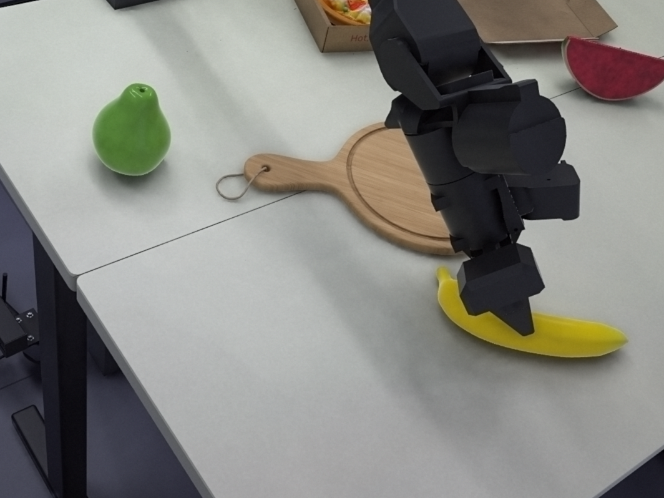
Camera distance of the green pear near (116, 141), in centimeters? Roughly is fine. 79 cm
Give the depth of the red watermelon slice near (598, 76) relative to the camera. Use centimeters. Roughly is fine. 107 cm
Along the camera's viewing axis, how much farther is pixel (74, 482) than pixel (468, 398), in centimeters? Roughly is fine. 58 cm
Which of pixel (477, 392) and pixel (418, 193) is the camera farther from? Pixel (418, 193)
From this vantage point, how far off is pixel (623, 346), in centimeters? Roughly is fine. 82 cm
How far does pixel (375, 492) lie from the point of view of this shot, in centimeters? Roughly is fine. 67 cm
